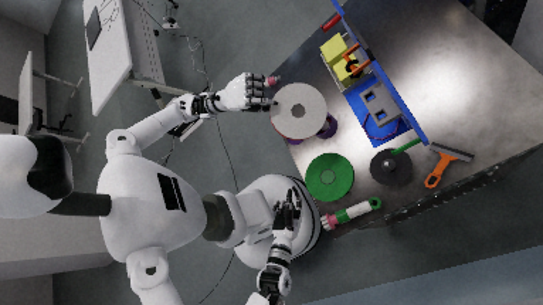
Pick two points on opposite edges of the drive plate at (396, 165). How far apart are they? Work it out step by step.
Actual span ≈ 9.1 cm
Edges: (384, 150), (397, 184)
Span in pixels = sqrt((397 - 384)^2 + (184 - 150)^2) = 36 px
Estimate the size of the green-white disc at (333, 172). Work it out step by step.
Actual span ≈ 13.8 cm
Edges: (312, 194), (347, 159)
Span in pixels = sqrt((347 - 312)^2 + (194 - 159)^2) = 49 px
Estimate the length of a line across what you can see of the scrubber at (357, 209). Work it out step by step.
Actual span ≈ 11.5 cm
Edges: (337, 218), (381, 200)
Span in pixels = sqrt((381 - 337)^2 + (218 - 200)^2) = 48 px
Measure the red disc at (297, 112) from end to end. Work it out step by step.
Actual span ≈ 14.1 cm
Edges: (269, 112), (327, 112)
Span in pixels = 327 - 269 = 58 px
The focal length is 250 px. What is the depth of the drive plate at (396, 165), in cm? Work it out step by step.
Depth = focal length * actual span / span in pixels = 250 * 9.1 / 36 = 63.2 cm
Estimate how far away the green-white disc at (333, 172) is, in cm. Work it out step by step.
Depth = focal length * actual span / span in pixels = 250 * 13.8 / 49 = 70.4 cm
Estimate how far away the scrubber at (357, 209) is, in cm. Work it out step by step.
Depth = focal length * actual span / span in pixels = 250 * 11.5 / 48 = 59.9 cm
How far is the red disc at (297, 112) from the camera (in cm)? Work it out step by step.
Depth = focal length * actual span / span in pixels = 250 * 14.1 / 58 = 60.8 cm
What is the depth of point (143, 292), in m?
0.604
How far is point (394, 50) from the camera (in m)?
0.654
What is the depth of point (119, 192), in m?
0.663
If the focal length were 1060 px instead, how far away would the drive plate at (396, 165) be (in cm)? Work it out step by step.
Depth = focal length * actual span / span in pixels = 1060 * 9.1 / 36 = 267.9 cm
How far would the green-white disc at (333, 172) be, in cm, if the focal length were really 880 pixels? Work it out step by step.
Depth = focal length * actual span / span in pixels = 880 * 13.8 / 49 = 247.8 cm
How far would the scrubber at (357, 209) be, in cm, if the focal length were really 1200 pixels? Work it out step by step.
Depth = focal length * actual span / span in pixels = 1200 * 11.5 / 48 = 287.5 cm
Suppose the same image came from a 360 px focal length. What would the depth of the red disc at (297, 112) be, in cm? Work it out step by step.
Depth = focal length * actual span / span in pixels = 360 * 14.1 / 58 = 87.5 cm
